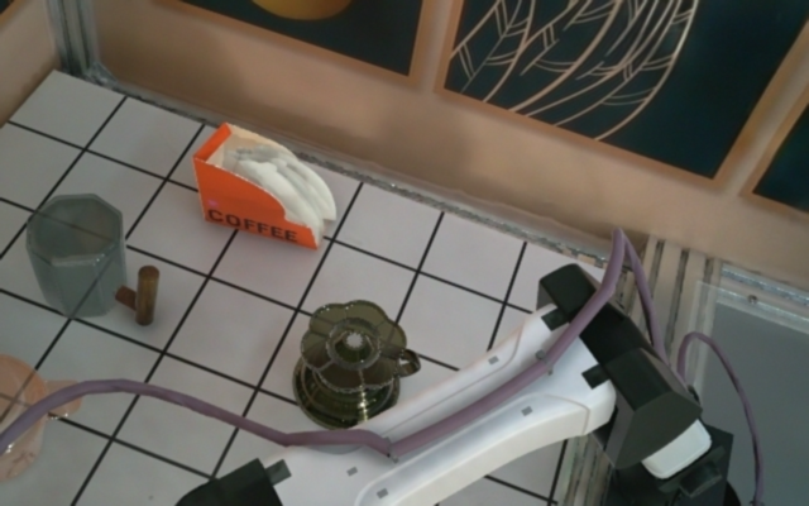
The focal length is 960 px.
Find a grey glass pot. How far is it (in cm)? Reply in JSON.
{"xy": [85, 277], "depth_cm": 89.3}
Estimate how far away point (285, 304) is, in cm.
99.5
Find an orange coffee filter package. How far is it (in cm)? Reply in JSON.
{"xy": [223, 187], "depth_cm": 96.3}
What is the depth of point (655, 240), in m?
1.122
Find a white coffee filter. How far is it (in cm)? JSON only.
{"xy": [320, 192], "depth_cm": 103.2}
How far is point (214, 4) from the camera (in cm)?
107.9
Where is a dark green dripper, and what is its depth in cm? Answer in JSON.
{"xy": [363, 392], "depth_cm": 90.2}
